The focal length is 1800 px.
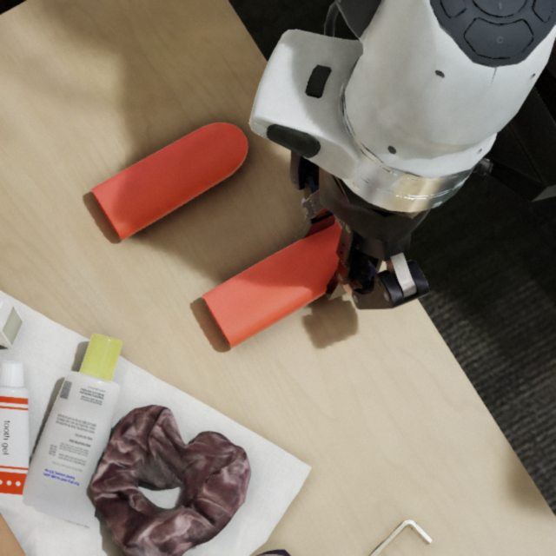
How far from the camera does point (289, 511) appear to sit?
117.3 centimetres

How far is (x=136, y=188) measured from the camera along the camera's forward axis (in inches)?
47.65

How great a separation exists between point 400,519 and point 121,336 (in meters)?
0.221

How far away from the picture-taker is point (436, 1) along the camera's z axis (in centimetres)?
87.5

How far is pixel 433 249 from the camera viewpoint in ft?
6.609

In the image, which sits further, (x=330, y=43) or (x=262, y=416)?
(x=262, y=416)

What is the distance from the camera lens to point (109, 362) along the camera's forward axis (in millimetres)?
1171

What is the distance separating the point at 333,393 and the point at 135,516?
0.154 m

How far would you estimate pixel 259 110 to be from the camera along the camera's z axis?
1.004m

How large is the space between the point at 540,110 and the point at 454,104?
180 mm

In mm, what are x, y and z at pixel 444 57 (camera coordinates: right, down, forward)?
(81, -108, 882)

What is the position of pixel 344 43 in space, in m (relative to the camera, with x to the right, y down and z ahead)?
(0.038, -0.133, 1.020)

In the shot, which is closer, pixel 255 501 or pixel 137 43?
pixel 255 501

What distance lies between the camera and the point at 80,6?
126.7 centimetres

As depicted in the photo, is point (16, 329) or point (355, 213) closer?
point (355, 213)

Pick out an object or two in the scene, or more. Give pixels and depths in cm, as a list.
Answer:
- small hex key (395,533): 116.4 cm
- purple scrunchie (162,459): 116.8 cm
- red case (274,296): 118.4 cm
- white bottle (77,440): 116.4 cm

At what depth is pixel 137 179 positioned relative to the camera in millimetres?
1212

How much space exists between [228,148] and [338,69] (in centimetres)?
22.0
